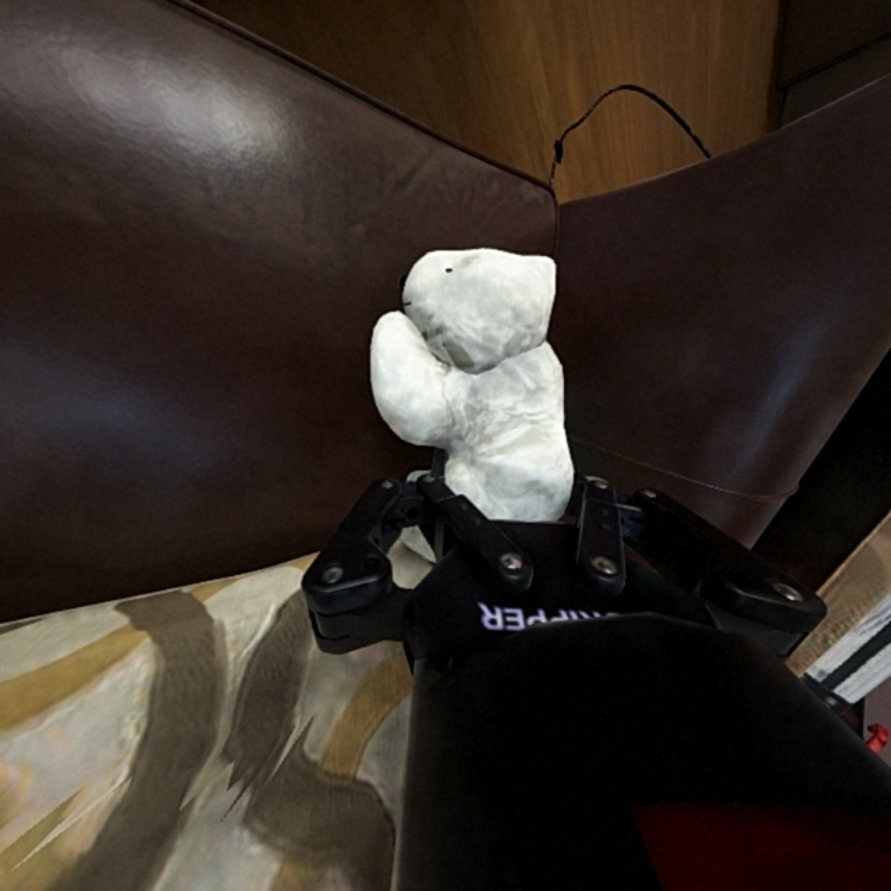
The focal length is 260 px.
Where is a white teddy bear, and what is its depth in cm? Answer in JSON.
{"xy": [465, 350], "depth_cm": 12.4}
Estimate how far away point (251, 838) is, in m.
0.10
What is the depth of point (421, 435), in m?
0.14
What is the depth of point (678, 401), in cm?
20.6
